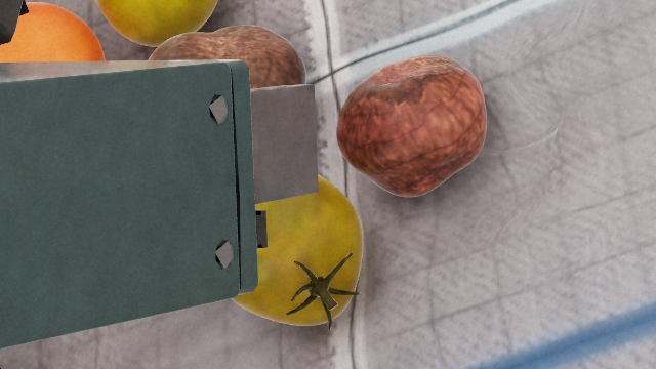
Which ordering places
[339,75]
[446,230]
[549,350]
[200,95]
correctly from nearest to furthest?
[200,95] < [549,350] < [446,230] < [339,75]

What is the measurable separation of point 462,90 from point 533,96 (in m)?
0.031

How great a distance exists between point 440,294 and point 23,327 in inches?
7.75

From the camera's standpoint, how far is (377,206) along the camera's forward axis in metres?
0.640

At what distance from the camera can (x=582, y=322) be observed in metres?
0.591

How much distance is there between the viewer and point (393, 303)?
62.0 centimetres

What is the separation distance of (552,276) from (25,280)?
19.7 centimetres

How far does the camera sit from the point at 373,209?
0.640m

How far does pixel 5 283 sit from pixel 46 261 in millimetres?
11

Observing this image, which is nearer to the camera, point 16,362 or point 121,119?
point 121,119

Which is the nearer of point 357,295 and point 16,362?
point 357,295

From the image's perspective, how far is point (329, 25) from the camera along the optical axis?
0.683 metres

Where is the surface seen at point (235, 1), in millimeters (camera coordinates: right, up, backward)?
(-25, 49, -704)

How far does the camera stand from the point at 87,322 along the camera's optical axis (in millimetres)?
446

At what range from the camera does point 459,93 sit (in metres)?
0.612

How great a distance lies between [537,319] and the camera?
23.51 inches

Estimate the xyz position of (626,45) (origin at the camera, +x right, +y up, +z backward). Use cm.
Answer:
(7.2, 3.3, -62.9)
